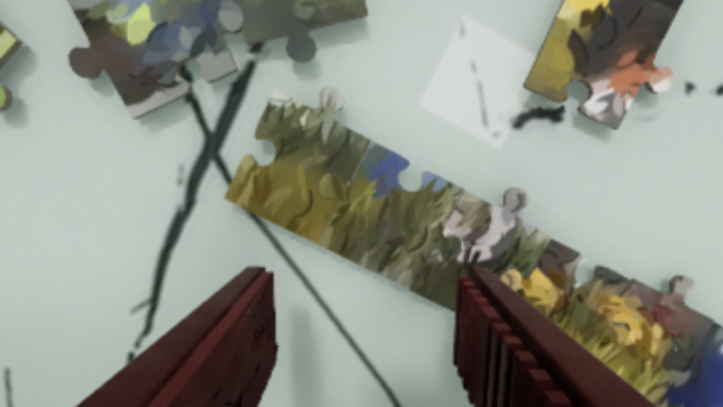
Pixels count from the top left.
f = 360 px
* **the orange yellow puzzle strip at (576, 42) observed depth (cm):** 9
* **the olive puzzle strip at (328, 152) observed depth (cm):** 10
* **the point at (618, 276) observed depth (cm):** 10
* **the point at (400, 216) observed depth (cm):** 10
* **the point at (304, 144) observed depth (cm):** 10
* **the point at (364, 228) observed depth (cm):** 10
* **measured distance the olive puzzle strip at (328, 152) to the orange yellow puzzle strip at (576, 42) (cm):** 7
